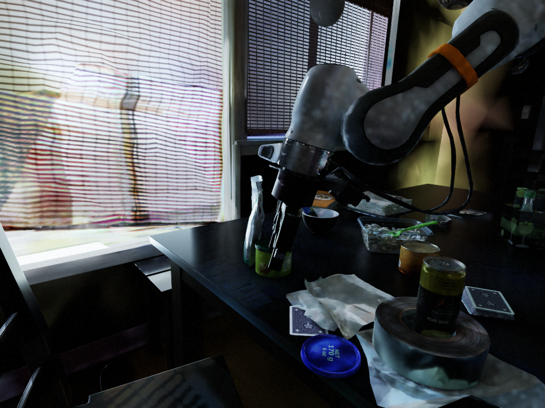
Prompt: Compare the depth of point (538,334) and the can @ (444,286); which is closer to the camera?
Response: can @ (444,286)

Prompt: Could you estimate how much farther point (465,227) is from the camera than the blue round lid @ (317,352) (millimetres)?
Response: 672

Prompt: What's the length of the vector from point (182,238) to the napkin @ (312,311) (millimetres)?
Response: 523

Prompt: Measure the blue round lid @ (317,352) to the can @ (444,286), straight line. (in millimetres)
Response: 201

